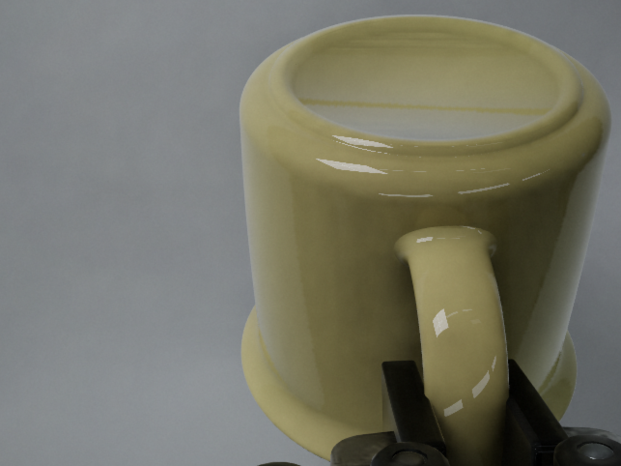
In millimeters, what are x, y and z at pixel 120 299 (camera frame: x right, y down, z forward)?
(-71, 25, 301)

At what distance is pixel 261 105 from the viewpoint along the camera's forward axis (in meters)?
0.179

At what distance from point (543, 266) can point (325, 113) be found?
5.7 cm

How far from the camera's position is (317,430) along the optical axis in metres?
0.205

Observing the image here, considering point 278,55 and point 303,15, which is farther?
point 303,15

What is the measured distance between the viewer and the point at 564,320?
197mm

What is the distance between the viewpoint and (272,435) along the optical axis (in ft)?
1.018

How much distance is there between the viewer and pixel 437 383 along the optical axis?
0.145 meters

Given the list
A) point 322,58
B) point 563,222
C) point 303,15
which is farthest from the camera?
point 303,15

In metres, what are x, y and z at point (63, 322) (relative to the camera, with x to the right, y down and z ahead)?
(-0.092, 0.033, 0.302)

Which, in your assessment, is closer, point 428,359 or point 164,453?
point 428,359

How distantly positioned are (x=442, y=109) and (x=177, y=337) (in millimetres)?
164

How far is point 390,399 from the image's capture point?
14.7 cm

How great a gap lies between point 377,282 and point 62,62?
171mm

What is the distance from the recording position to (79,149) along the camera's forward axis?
0.292 m

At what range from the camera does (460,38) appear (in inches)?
8.17

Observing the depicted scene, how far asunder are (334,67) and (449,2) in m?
0.110

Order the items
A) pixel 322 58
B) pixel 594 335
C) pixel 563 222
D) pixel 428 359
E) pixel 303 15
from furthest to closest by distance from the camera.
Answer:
1. pixel 594 335
2. pixel 303 15
3. pixel 322 58
4. pixel 563 222
5. pixel 428 359

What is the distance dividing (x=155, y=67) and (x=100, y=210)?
5.6 cm

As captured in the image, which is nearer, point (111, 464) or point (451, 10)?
point (451, 10)

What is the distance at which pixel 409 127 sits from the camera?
170 mm

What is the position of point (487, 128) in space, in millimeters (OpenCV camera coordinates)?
(37, -22, 169)

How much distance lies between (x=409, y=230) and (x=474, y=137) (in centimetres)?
2.3
